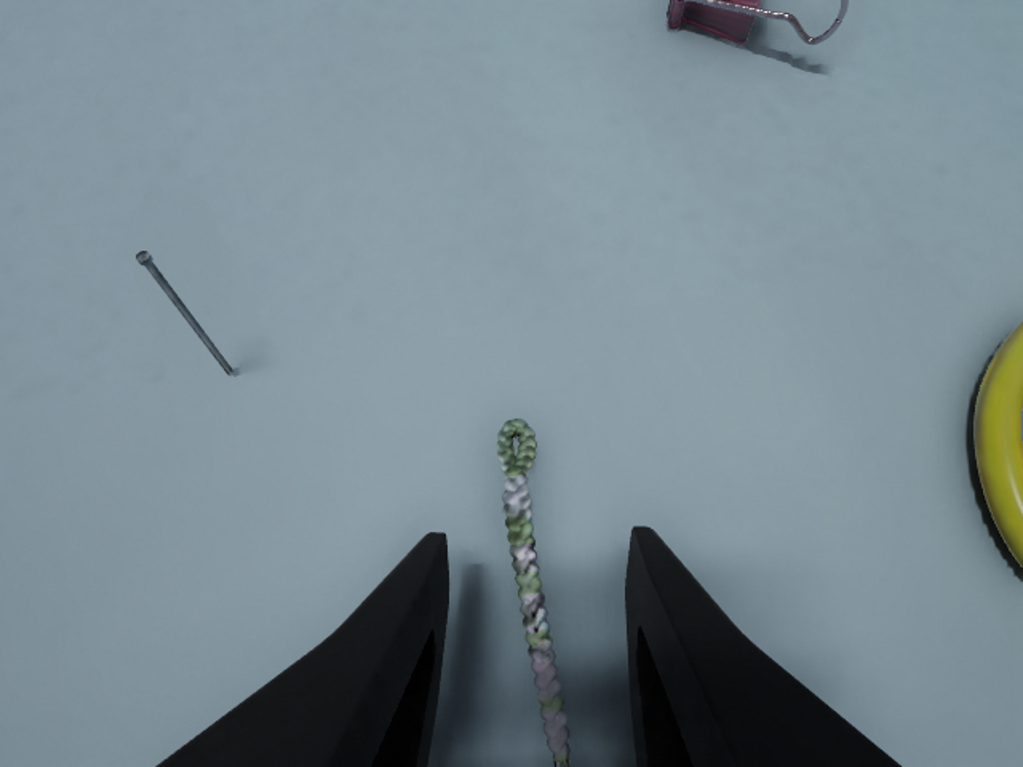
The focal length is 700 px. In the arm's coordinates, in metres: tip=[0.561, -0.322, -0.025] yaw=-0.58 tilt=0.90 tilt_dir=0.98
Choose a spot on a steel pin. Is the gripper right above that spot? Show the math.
Steel pin: pixel (144, 261)
Spot straight below the gripper: (536, 572)
Gap right in the picture ≈ -0.066 m
Gap up in the picture ≈ 0.043 m
Picture right, in the arm's axes = (cos(yaw), sin(yaw)) = (cos(-0.58), sin(-0.58)) = (0.836, -0.548)
Picture up, in the arm's axes = (-sin(yaw), cos(yaw)) = (0.548, 0.836)
Move = gap right × picture right + gap up × picture up = -0.066 × (0.836, -0.548) + 0.043 × (0.548, 0.836) = (-0.032, 0.072) m
Goal = tip + move = (0.561, -0.322) + (-0.032, 0.072) = (0.529, -0.250) m
Distance to move = √((-0.032)² + 0.072²) = 0.079 m
Lined up (within 0.02 m)? 0.079 ≥ 0.02, so no
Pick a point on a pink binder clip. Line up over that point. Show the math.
Pink binder clip: pixel (728, 13)
Spot straight below the gripper: (536, 572)
Gap right in the picture ≈ 0.044 m
Gap up in the picture ≈ 0.140 m
Picture right, in the arm's axes = (cos(yaw), sin(yaw)) = (cos(-0.58), sin(-0.58)) = (0.836, -0.548)
Picture up, in the arm's axes = (-sin(yaw), cos(yaw)) = (0.548, 0.836)
Move = gap right × picture right + gap up × picture up = 0.044 × (0.836, -0.548) + 0.140 × (0.548, 0.836) = (0.114, 0.093) m
Goal = tip + move = (0.561, -0.322) + (0.114, 0.093) = (0.675, -0.229) m
Distance to move = √(0.114² + 0.093²) = 0.147 m
Lined up before moving (within 0.02 m)? 0.147 ≥ 0.02, so no
